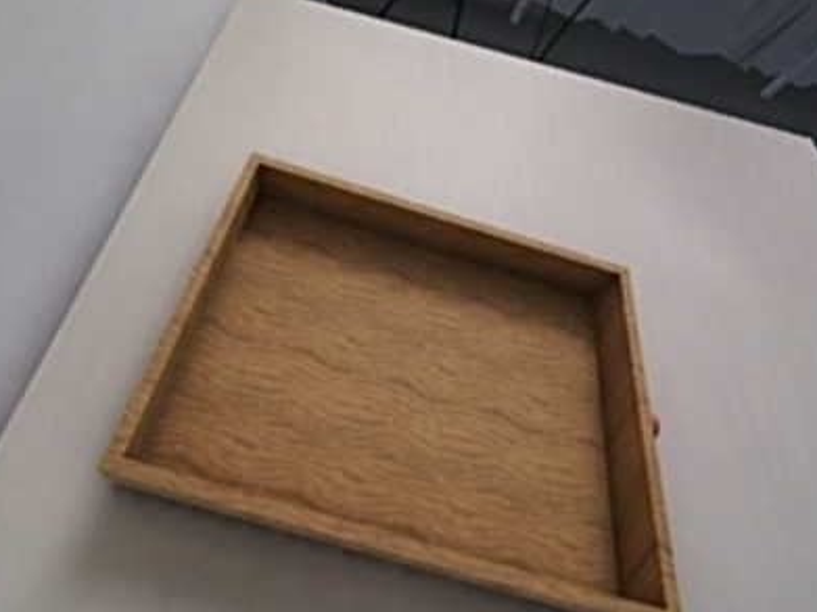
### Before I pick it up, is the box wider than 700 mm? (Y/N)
N.

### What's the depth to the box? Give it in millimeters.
325 mm.

